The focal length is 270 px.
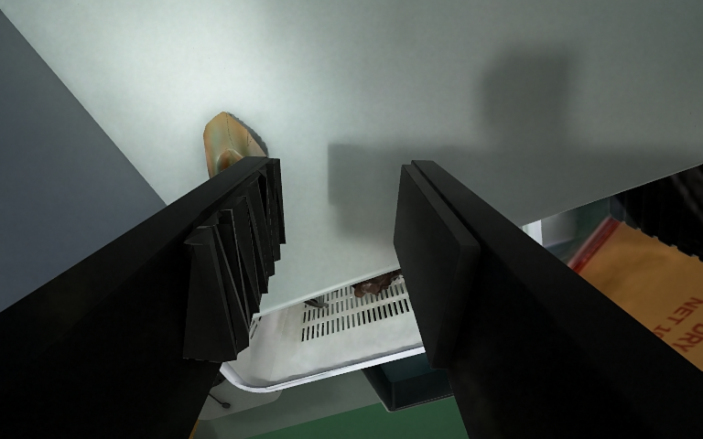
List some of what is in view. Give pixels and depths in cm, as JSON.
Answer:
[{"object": "white basket", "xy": [288, 367], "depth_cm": 58.4}]

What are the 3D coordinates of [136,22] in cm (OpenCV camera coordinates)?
(-7.8, -7.2, 9.8)

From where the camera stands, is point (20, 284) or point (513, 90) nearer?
point (513, 90)

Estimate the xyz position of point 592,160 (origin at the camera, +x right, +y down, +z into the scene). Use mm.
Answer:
(111, -27, 124)

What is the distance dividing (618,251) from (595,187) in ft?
4.265

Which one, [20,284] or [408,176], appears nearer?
[408,176]

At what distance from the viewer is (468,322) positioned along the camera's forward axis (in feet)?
0.136

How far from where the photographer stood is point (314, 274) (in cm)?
15.0

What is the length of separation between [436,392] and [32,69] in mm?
1302

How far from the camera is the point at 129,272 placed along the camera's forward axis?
0.097 ft

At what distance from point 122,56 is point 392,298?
609 mm

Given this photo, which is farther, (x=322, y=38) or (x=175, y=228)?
(x=322, y=38)

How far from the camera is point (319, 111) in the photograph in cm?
11.2

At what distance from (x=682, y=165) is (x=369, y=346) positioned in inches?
20.93

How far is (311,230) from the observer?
0.137m

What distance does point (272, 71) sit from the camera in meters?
0.106

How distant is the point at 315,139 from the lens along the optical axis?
0.117 meters

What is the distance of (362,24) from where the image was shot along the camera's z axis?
100 millimetres
